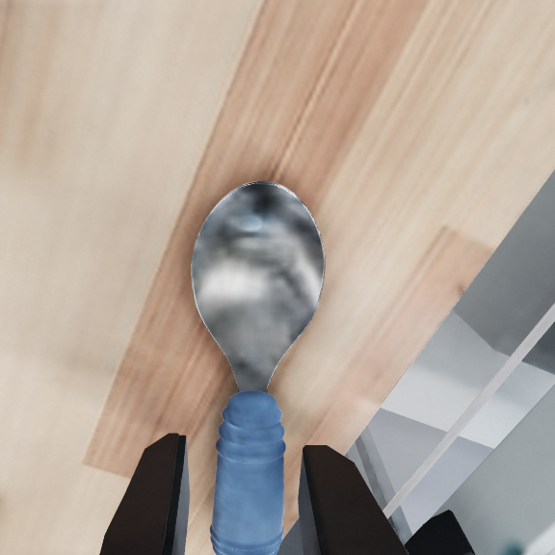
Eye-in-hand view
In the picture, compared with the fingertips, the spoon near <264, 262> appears higher.
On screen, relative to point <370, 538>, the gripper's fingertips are higher.
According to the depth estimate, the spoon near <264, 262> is 3.9 inches from the camera.
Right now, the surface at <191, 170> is 3.2 inches from the gripper tips.
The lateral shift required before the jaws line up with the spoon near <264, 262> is 0.2 inches to the right.
